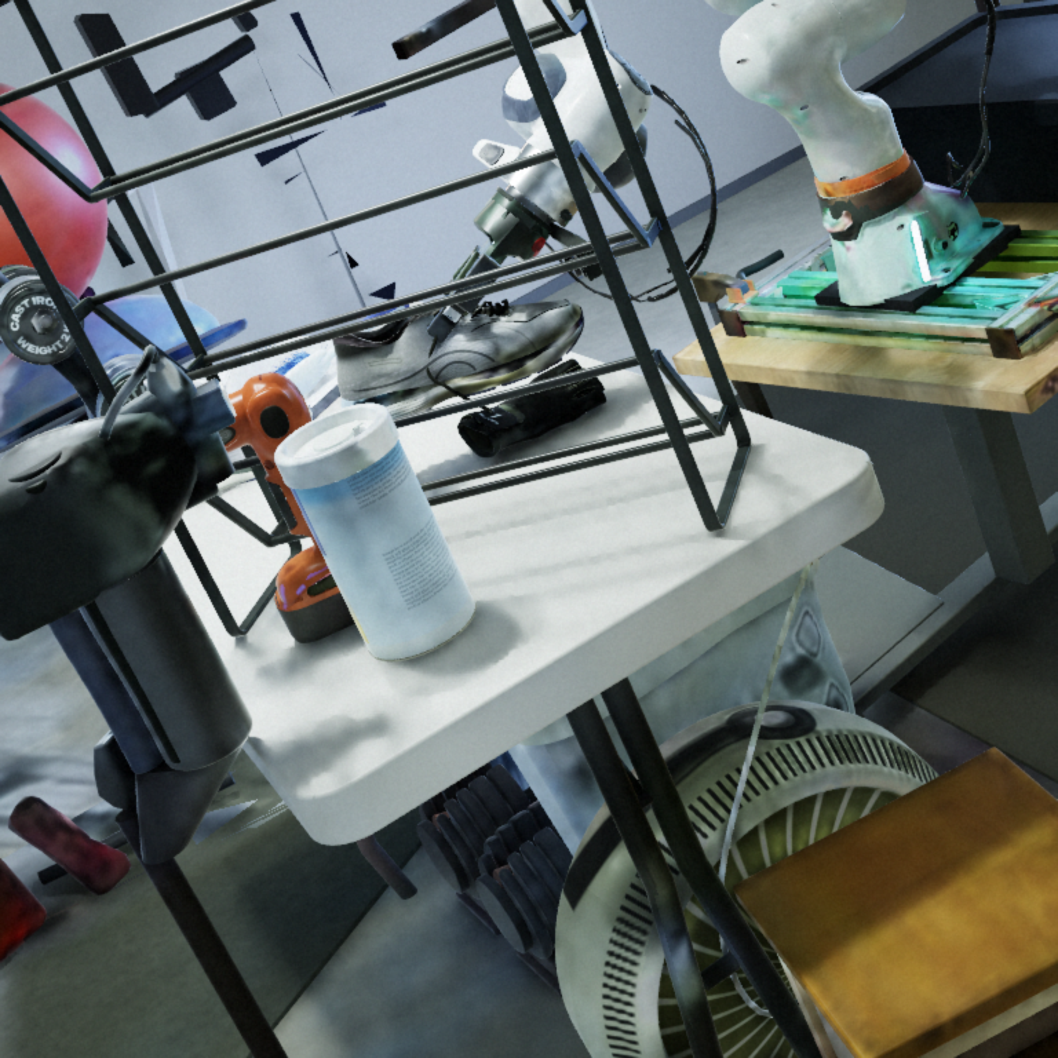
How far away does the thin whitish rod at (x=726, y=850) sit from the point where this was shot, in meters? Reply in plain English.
It's 1.79 m away.
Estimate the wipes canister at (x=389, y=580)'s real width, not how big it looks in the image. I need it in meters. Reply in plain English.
Looks like 0.11 m.
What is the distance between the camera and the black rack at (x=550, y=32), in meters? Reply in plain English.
I'd say 1.56 m.
